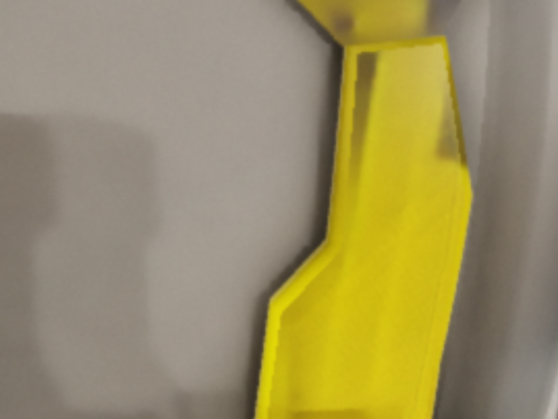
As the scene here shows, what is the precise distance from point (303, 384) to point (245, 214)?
0.04 m

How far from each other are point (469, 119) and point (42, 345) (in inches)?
5.05

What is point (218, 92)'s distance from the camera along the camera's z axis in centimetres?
13.3

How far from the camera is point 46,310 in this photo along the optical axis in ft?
0.47

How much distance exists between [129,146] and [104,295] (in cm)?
4.0

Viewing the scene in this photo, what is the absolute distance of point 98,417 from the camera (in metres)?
0.15

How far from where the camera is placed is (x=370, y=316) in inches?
5.26

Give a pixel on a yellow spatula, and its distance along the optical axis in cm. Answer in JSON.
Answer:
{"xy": [359, 370], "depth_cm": 13.6}

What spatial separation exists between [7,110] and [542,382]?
0.16 meters

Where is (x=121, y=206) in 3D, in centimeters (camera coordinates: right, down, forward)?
(-3.9, -0.1, 13.8)

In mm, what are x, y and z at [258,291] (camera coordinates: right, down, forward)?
(-5, 21, 143)

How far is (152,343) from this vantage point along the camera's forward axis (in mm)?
144

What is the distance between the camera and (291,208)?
13.9cm

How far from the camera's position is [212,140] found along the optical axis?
0.444 ft

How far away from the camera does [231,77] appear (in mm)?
133
